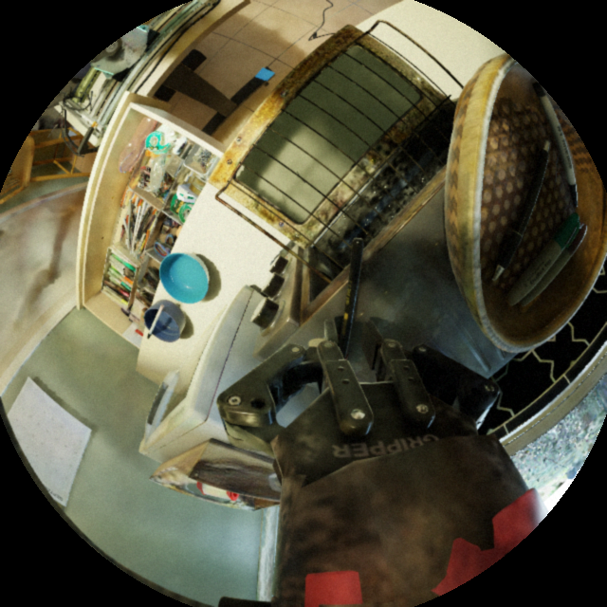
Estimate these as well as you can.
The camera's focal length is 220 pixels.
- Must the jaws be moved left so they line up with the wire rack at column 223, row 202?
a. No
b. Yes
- b
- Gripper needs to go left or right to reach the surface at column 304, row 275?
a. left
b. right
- a
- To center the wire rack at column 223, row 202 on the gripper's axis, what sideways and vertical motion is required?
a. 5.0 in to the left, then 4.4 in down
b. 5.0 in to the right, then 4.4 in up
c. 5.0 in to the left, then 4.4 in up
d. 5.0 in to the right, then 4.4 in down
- c
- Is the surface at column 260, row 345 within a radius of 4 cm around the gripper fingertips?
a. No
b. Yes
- a
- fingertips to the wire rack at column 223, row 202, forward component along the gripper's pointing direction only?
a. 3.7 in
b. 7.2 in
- a
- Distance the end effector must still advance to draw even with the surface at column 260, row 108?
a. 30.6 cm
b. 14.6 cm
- b
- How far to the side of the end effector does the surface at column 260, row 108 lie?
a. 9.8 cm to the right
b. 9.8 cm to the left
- b
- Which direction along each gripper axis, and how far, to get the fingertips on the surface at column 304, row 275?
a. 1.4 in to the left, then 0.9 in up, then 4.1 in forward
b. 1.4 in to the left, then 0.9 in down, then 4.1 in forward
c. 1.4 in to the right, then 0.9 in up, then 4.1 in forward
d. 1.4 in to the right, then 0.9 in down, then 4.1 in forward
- a
